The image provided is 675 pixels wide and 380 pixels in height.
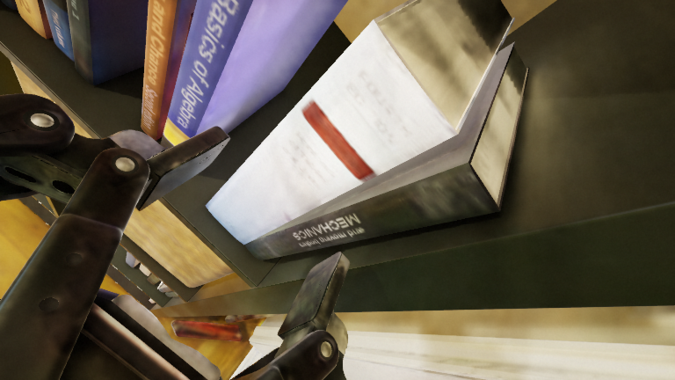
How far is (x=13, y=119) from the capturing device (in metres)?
0.067

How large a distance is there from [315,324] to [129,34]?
0.896ft

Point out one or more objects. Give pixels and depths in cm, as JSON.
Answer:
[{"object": "thick white book", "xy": [426, 84], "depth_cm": 11.5}]

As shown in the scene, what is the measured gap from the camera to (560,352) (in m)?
0.415

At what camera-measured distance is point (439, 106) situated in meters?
0.116

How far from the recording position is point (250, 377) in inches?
3.08

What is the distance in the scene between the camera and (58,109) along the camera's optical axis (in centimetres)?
7.5

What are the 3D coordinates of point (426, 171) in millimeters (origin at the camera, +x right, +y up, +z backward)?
(37, 7, -125)

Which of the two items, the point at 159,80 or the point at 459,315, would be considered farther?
the point at 459,315

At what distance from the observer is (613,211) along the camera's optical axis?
83 mm

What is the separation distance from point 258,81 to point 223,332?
1.203 meters

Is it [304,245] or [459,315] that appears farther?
[459,315]

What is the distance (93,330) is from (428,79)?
0.124 m

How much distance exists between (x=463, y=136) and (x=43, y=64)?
0.325m

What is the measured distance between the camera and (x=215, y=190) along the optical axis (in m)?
0.292

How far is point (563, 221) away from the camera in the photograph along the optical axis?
0.092m

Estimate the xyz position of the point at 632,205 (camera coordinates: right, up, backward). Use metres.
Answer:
(0.079, -0.004, -0.080)

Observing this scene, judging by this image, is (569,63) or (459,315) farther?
(459,315)
